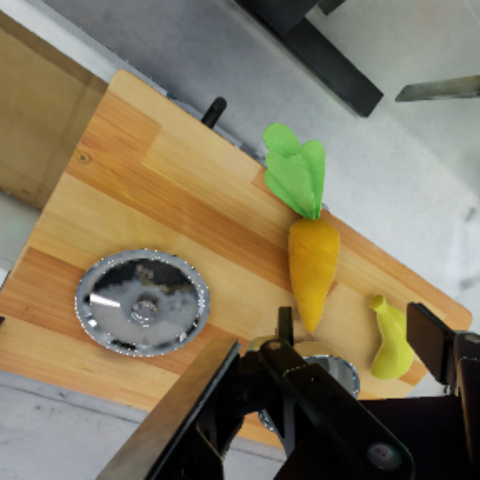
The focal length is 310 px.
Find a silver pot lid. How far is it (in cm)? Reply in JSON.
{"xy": [164, 320], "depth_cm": 25.7}
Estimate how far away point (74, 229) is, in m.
0.22
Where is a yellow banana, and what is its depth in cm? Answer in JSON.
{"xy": [389, 359], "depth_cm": 30.0}
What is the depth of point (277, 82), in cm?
73.4
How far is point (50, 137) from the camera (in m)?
0.27
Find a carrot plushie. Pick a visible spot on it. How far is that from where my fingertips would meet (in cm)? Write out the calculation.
Where the fingertips would meet: pixel (348, 317), depth ≈ 16.6 cm
Carrot plushie: pixel (297, 165), depth ≈ 22.0 cm
Ahead = object depth − fingertip depth = 22.0 − 16.6 = 5.4 cm
Right of the fingertips ≈ -2.5 cm
Down from the fingertips ≈ -9.2 cm
Distance = √(ahead² + right² + down²) = √(5.4² + (-2.5)² + (-9.2)²) = 11.0 cm
